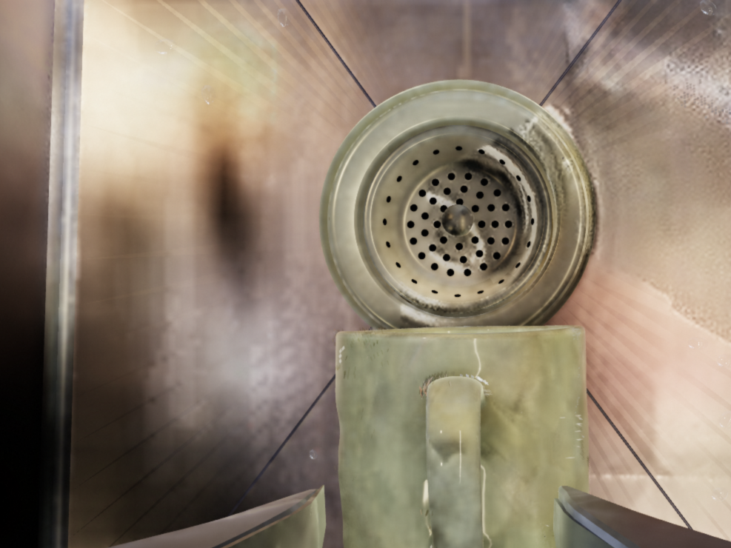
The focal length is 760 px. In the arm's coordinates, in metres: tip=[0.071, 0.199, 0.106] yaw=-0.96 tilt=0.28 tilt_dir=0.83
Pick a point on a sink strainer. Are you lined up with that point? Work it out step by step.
Sink strainer: pixel (466, 202)
Going straight down, the gripper lands at: (443, 490)
Gap right in the image ≈ -0.003 m
Gap up in the image ≈ 0.096 m
Image right, in the arm's axes = (cos(yaw), sin(yaw)) = (cos(-0.96), sin(-0.96)) = (0.574, -0.819)
Image up, in the arm's axes = (-sin(yaw), cos(yaw)) = (0.819, 0.574)
Move = gap right × image right + gap up × image up = -0.003 × (0.574, -0.819) + 0.096 × (0.819, 0.574) = (0.077, 0.058) m
Goal = tip + move = (0.071, 0.199) + (0.077, 0.058) = (0.148, 0.257) m
Distance to move = √(0.077² + 0.058²) = 0.096 m
Lined up (within 0.02 m)? 0.096 ≥ 0.02, so no
